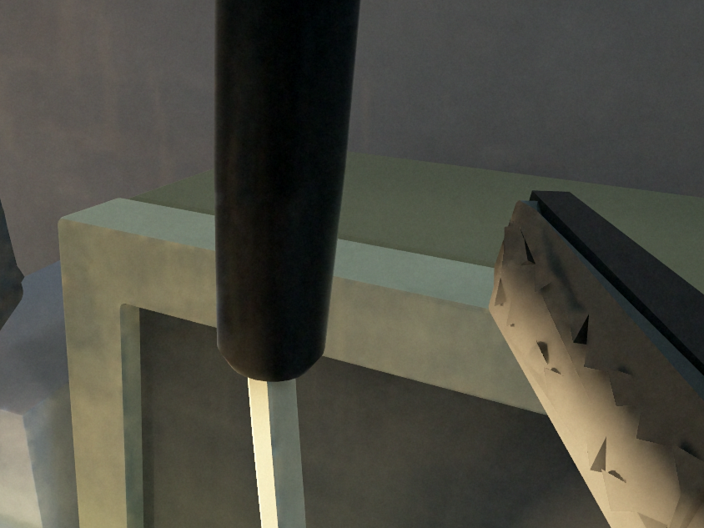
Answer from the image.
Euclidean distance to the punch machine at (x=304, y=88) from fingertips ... 35 mm
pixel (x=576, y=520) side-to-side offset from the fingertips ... Right by 122 mm
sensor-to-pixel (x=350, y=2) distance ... 90 mm
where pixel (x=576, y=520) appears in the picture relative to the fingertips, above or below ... Below
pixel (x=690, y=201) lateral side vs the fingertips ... Right
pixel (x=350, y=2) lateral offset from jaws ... Right by 14 mm
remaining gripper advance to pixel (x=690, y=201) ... 280 mm
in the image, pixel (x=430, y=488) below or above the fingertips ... Below
